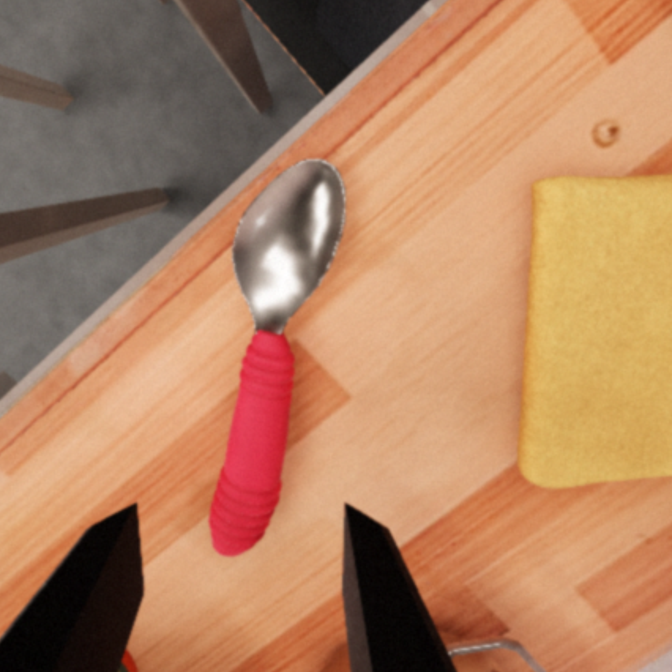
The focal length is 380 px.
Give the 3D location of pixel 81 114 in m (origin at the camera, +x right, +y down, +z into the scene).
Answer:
(-0.565, -0.490, 0.656)

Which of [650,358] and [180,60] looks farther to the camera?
[180,60]

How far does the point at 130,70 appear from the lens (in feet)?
2.058

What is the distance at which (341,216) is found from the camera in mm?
114

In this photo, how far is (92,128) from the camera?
673mm

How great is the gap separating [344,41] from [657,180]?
42.1cm

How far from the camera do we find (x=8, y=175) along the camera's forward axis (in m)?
0.698

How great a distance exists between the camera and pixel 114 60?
0.614 m

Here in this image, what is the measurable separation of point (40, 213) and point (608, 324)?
0.523 m

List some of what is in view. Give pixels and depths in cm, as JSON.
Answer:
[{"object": "spoon", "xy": [294, 224], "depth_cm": 11.9}]

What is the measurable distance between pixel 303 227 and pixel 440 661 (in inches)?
3.83

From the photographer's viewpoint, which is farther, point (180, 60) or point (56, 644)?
point (180, 60)

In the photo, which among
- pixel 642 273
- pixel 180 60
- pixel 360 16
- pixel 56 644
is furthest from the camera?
pixel 180 60

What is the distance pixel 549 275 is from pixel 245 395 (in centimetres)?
10.5

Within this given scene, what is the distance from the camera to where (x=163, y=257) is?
0.322 feet

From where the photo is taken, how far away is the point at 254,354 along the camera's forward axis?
0.414 ft

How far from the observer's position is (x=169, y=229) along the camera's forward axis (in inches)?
31.38

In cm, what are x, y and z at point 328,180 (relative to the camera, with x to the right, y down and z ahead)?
(-0.3, -5.2, 11.0)
